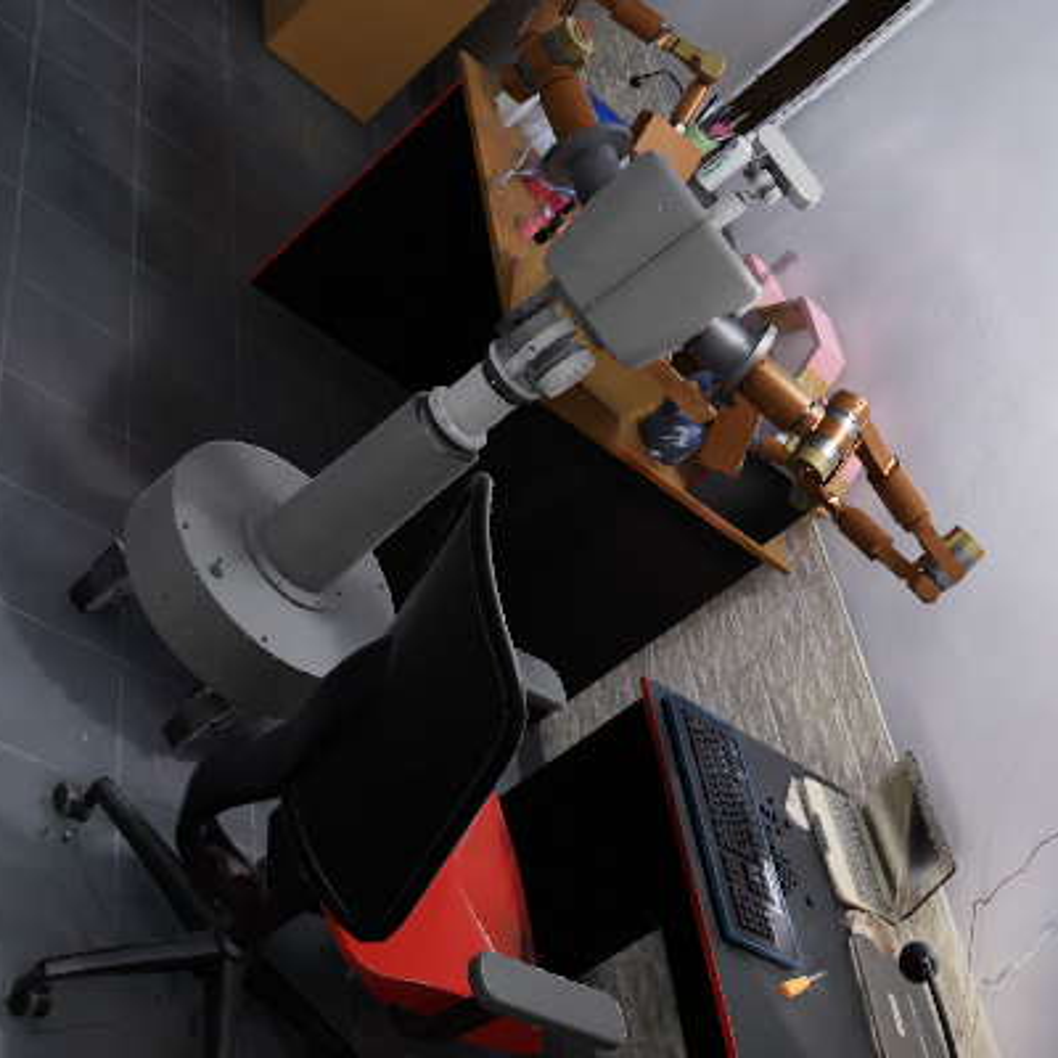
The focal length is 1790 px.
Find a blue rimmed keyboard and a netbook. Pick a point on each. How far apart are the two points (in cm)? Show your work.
Blue rimmed keyboard: at (723, 813), depth ≈ 299.6 cm
Netbook: at (903, 829), depth ≈ 330.6 cm
Offset across the image ≈ 36.7 cm
Depth offset = 330.6 - 299.6 = 31.0 cm
Total distance = √(offset across the image² + depth offset²) = √(36.7² + 31.0²) = 48.0 cm
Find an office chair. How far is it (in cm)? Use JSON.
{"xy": [355, 805], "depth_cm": 253.3}
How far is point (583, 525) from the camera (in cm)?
373.3
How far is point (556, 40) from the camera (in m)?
3.11
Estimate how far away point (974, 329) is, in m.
3.88
